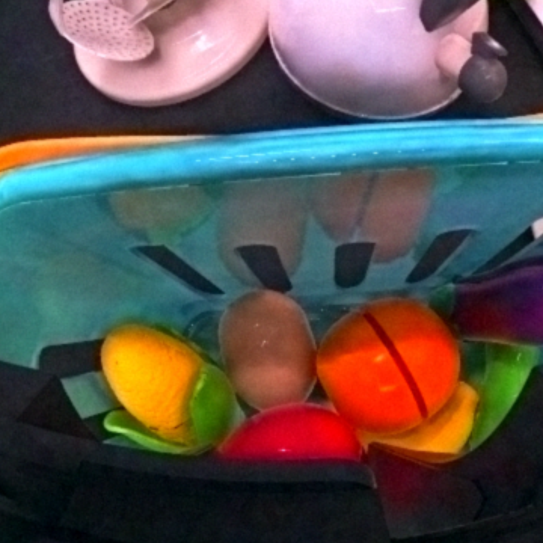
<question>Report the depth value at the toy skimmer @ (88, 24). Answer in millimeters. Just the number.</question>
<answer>180</answer>
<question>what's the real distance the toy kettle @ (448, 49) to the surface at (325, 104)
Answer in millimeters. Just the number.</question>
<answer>71</answer>
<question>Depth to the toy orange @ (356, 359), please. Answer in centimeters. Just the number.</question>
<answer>14.8</answer>
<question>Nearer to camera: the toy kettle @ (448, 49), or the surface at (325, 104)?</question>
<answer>toy kettle @ (448, 49)</answer>
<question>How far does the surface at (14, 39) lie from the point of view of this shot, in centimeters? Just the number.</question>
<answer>23.9</answer>
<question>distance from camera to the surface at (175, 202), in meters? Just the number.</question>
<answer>0.089</answer>
